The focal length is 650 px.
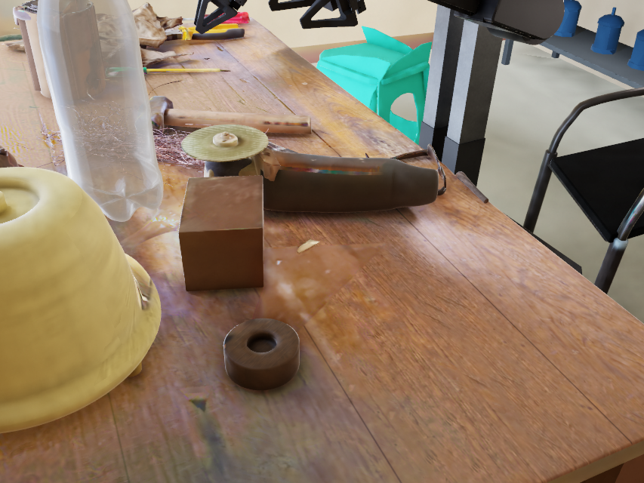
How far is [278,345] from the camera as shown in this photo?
59.2 centimetres

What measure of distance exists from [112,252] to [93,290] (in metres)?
0.044

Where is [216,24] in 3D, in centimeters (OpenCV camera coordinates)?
(-19.1, -39.3, 117.5)

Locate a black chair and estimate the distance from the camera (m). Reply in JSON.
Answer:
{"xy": [627, 185], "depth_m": 1.659}

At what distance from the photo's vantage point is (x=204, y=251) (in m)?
0.668

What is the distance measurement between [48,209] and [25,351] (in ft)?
0.377

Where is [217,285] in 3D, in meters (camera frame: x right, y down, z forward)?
(-0.112, 0.047, 0.696)

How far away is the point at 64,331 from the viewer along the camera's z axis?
0.528m

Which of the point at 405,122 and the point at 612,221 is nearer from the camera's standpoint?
the point at 612,221

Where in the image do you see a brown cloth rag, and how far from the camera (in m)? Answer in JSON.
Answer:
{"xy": [150, 24], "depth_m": 1.341}

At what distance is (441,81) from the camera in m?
1.483

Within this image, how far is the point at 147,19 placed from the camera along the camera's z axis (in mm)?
1359

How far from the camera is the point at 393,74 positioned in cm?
221.1

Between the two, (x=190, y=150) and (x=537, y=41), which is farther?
(x=537, y=41)

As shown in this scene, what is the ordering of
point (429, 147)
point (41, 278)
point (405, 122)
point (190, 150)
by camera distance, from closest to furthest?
1. point (41, 278)
2. point (190, 150)
3. point (429, 147)
4. point (405, 122)

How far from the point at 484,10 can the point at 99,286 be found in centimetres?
78.9

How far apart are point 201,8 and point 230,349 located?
0.773m

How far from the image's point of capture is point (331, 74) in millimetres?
2306

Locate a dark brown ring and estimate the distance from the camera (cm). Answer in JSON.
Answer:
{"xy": [254, 352], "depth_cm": 58.4}

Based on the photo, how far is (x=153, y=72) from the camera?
4.008ft

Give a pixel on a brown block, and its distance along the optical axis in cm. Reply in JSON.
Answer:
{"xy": [214, 234], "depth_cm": 65.8}
